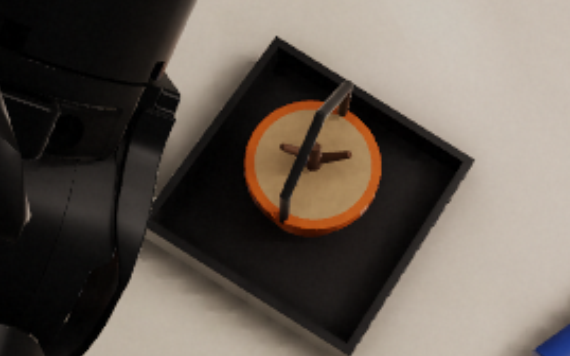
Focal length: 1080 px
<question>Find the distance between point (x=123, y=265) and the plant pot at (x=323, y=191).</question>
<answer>About 25.5 cm apart.</answer>
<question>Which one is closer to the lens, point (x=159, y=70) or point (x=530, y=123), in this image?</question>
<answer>Point (x=159, y=70) is in front.</answer>
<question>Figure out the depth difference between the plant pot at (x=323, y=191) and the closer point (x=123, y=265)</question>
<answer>25.2 cm more distance.</answer>
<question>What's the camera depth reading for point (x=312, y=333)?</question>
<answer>It's roughly 44.3 cm from the lens.</answer>
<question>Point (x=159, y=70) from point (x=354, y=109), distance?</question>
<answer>Roughly 30.3 cm.</answer>
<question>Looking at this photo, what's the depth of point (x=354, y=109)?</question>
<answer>Roughly 49.1 cm from the viewpoint.</answer>
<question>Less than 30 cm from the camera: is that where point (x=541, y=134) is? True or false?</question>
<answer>false</answer>
